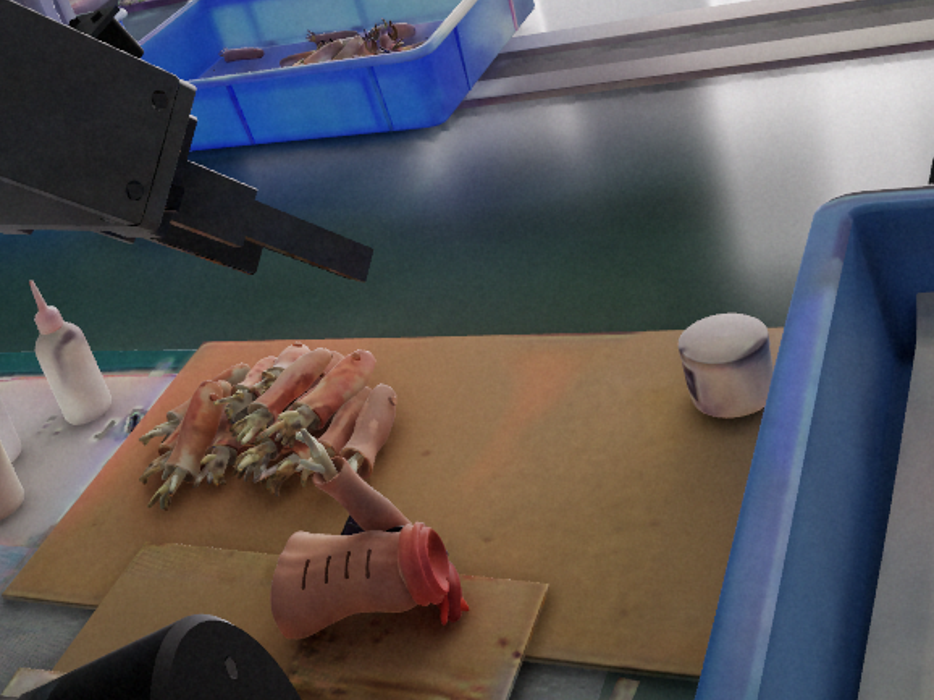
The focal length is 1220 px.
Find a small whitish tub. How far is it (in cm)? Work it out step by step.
Pixel: (724, 348)
Edge pixels: (718, 315), (738, 417)
Size in pixels = √((738 − 718)² + (417 − 315)²) = 104 px
Physical size ≈ 5.2 cm
Distance = focal length × physical size / size in pixels = 1220 × 5.2 / 104 = 61.0 cm
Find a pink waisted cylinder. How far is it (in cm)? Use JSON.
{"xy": [374, 576], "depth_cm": 52.6}
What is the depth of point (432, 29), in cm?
128.0
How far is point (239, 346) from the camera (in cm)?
82.0
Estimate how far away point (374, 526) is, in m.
0.542
